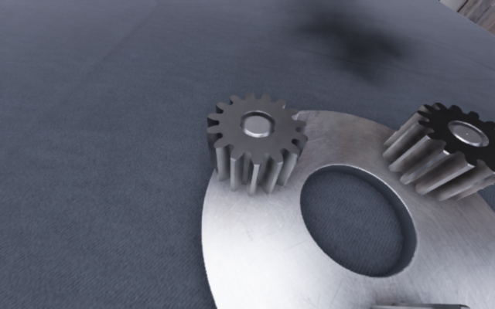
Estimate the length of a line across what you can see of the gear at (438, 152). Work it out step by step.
True size ≈ 4.8 cm
Opposite edges: (438, 102), (438, 200)
Size in the image = 200 - 102 = 98 px
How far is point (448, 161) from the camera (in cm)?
8.4
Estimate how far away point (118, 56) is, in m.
0.165
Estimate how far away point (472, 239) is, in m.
0.084
